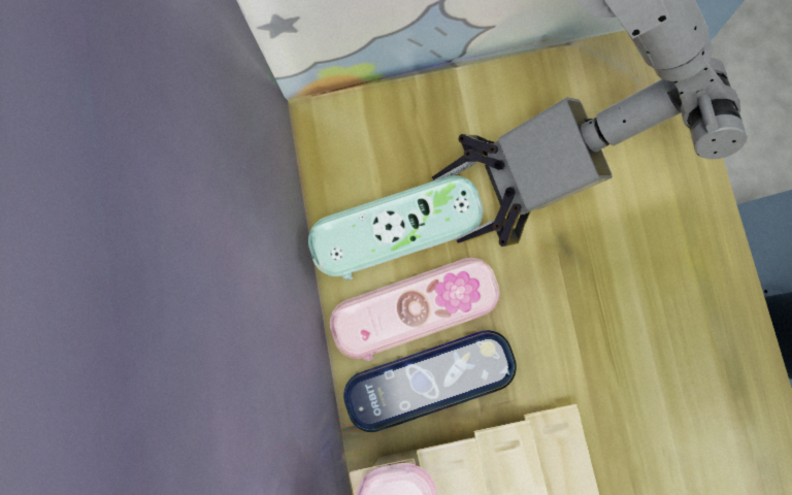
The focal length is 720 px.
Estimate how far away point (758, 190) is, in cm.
168.3
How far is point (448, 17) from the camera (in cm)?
88.8
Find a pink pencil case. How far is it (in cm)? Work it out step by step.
Location: (432, 314)
Opposite edges: (334, 338), (497, 280)
Apparent size = sqrt((497 - 334)**2 + (338 - 280)**2) = 173 px
Actual size ~ 21.9 cm
Depth = focal length * actual size / apparent size = 720 * 21.9 / 173 = 91.1 cm
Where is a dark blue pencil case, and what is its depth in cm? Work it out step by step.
Location: (411, 375)
Opposite edges: (346, 409), (513, 352)
Apparent size = sqrt((513 - 346)**2 + (409 - 352)**2) = 176 px
Actual size ~ 22.0 cm
Depth = focal length * actual size / apparent size = 720 * 22.0 / 176 = 90.0 cm
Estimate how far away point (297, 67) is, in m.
0.927
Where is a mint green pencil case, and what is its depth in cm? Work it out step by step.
Location: (383, 228)
Opposite edges: (312, 256), (480, 200)
Apparent size = sqrt((480 - 312)**2 + (256 - 200)**2) = 177 px
Actual size ~ 21.7 cm
Depth = focal length * actual size / apparent size = 720 * 21.7 / 177 = 88.3 cm
